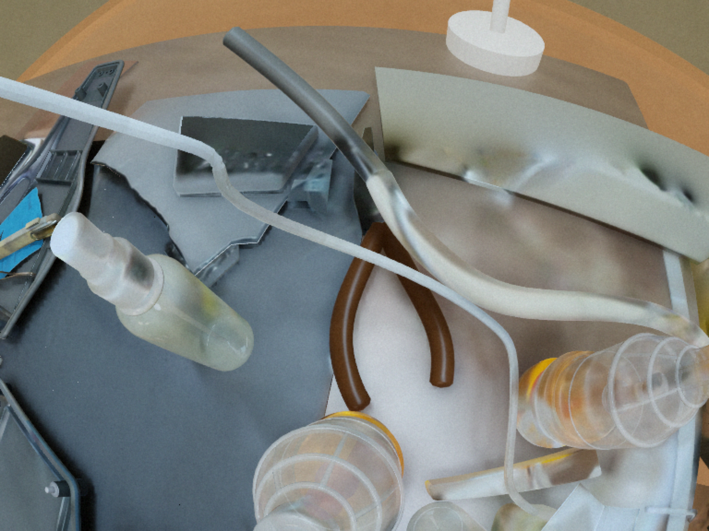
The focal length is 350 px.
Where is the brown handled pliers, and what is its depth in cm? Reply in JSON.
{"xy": [353, 283], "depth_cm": 18.5}
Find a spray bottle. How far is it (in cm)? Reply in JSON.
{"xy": [175, 306], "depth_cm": 10.9}
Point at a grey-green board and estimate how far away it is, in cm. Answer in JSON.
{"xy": [669, 184], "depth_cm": 21.3}
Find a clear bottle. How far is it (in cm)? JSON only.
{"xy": [570, 409], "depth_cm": 10.9}
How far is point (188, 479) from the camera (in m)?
0.15
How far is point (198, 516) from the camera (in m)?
0.14
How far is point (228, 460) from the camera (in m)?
0.16
